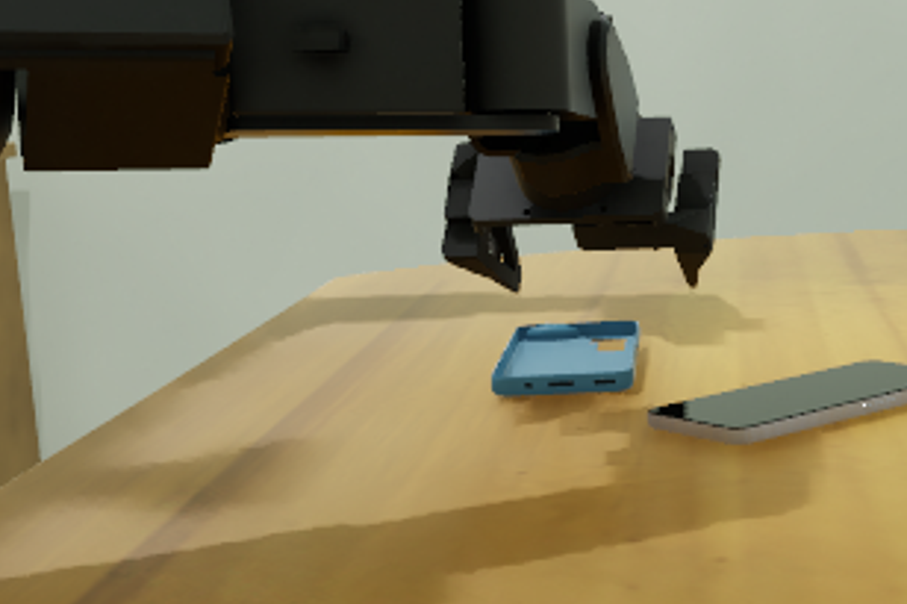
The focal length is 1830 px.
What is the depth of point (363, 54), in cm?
78.0
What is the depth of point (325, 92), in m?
0.774
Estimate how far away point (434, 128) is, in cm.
79.9
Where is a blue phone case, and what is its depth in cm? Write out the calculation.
Pixel: (534, 352)
Edges: (497, 361), (638, 355)
Span in the image = √((638 - 497)² + (361 - 355)²) = 141 px
Actual span ≈ 8.6 cm
Distance = focal length × actual span / span in the image = 1830 × 8.6 / 141 = 111.6 cm
